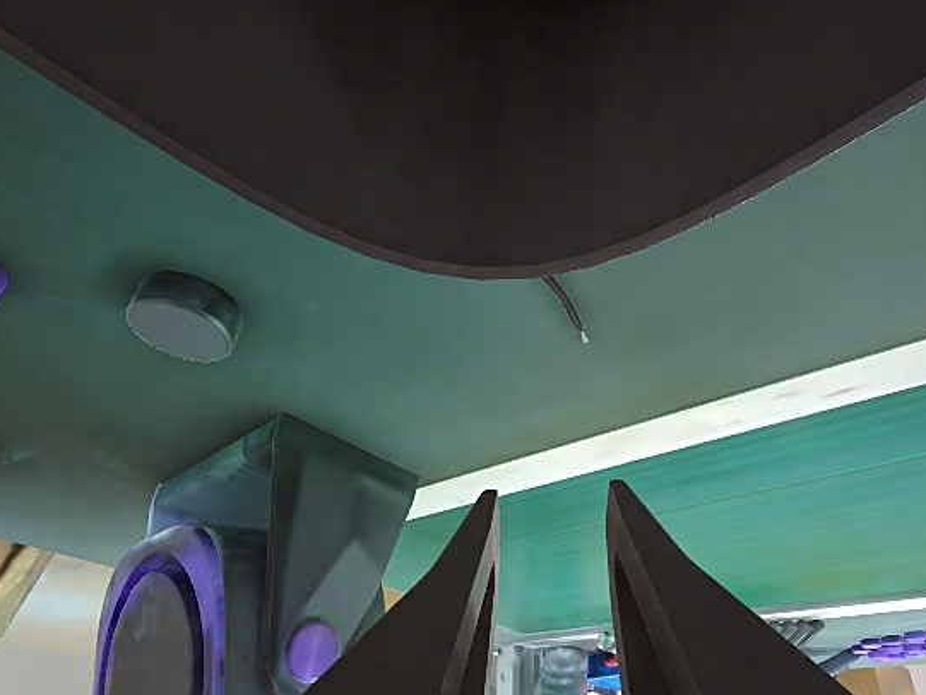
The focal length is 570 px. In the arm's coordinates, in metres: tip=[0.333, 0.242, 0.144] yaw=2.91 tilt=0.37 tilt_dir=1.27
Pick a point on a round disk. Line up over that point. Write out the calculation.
Round disk: at (184, 307)
Spot straight below the gripper: (557, 187)
Gap right in the picture ≈ -0.140 m
Gap up in the picture ≈ -0.043 m
Picture right, in the arm's axes = (cos(yaw), sin(yaw)) = (cos(2.91), sin(2.91)) = (-0.973, 0.230)
Picture up, in the arm's axes = (-sin(yaw), cos(yaw)) = (-0.230, -0.973)
Move = gap right * picture right + gap up * picture up = -0.140 * (-0.973, 0.230) + (-0.043) * (-0.230, -0.973) = (0.146, 0.010) m
Target = tip + move = (0.333, 0.242) + (0.146, 0.010) = (0.479, 0.252) m
Distance to move = sqrt(0.146^2 + 0.010^2) = 0.146 m
Lined up before the move (within 0.02 m)? 0.146 >= 0.02, so no
